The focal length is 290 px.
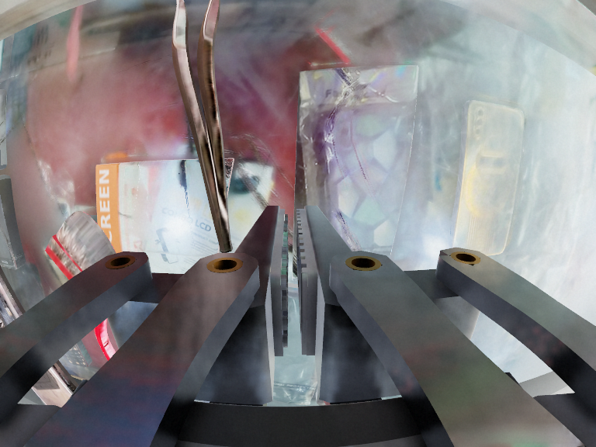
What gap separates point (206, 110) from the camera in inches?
3.82

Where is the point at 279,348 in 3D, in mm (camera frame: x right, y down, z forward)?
(-4, 28, 60)

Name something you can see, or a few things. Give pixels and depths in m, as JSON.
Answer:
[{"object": "curved metal tweezers", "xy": [213, 179], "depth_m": 0.104}]

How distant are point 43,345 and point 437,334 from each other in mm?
46

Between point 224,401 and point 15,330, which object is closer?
point 15,330

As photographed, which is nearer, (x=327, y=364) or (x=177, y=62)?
(x=327, y=364)

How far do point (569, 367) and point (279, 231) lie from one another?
0.235 ft

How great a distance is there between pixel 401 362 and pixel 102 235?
0.133 metres

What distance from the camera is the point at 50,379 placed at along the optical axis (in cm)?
13.5

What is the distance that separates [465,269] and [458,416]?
3.1 cm

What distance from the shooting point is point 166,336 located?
2.8 centimetres

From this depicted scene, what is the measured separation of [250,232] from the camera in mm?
77

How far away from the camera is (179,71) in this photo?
3.59 inches

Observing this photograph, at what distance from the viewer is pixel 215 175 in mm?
104

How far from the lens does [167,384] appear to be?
0.069 feet

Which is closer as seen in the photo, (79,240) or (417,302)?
(417,302)

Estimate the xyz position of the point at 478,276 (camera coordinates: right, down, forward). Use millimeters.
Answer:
(29, 8, 40)

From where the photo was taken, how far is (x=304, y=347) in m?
0.062
